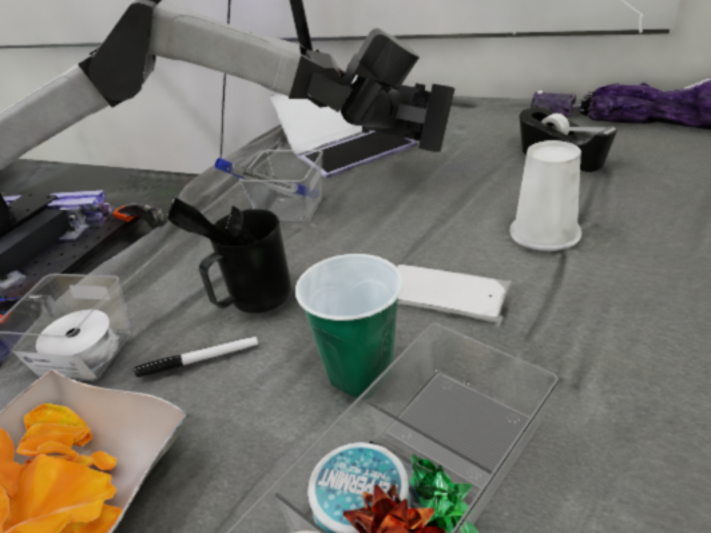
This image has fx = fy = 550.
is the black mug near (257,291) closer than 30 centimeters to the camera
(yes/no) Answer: No
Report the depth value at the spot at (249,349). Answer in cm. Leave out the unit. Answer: 62
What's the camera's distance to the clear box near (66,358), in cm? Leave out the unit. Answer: 58
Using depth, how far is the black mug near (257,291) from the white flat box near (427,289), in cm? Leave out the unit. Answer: 20
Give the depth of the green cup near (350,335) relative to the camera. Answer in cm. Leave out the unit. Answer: 48
